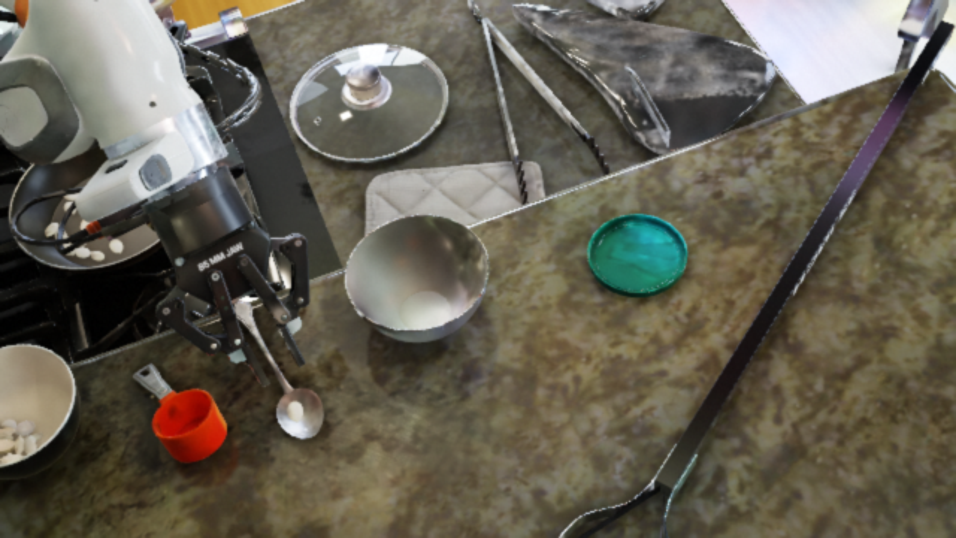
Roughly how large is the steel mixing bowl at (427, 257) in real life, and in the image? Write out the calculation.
True size: about 12.2 cm
Opposite edges: (345, 278), (488, 278)
Size in pixels = 488 - 345 = 143 px
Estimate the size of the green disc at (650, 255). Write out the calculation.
True size: about 8.9 cm
Opposite edges: (587, 255), (686, 255)
Size in pixels = 686 - 587 = 99 px
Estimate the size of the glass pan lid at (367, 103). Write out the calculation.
True size: about 19.3 cm
Opposite edges: (289, 103), (447, 103)
Size in pixels = 447 - 289 = 158 px
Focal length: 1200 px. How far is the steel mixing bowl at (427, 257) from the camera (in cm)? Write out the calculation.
Depth = focal length * true size / size in pixels = 1200 * 12.2 / 143 = 102.4 cm
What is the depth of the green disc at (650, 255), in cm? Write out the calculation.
Depth = focal length * true size / size in pixels = 1200 * 8.9 / 99 = 107.9 cm
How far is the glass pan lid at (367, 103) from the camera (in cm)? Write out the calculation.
Depth = focal length * true size / size in pixels = 1200 * 19.3 / 158 = 146.6 cm
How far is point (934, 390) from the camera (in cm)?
97.7
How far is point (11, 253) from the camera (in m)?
1.295
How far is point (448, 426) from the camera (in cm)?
99.4
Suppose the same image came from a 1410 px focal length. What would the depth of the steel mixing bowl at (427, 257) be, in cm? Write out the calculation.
Depth = focal length * true size / size in pixels = 1410 * 12.2 / 143 = 120.3 cm
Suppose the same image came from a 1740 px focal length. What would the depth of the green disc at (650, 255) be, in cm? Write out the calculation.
Depth = focal length * true size / size in pixels = 1740 * 8.9 / 99 = 156.4 cm
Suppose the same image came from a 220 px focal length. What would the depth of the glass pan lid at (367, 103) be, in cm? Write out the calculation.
Depth = focal length * true size / size in pixels = 220 * 19.3 / 158 = 26.9 cm
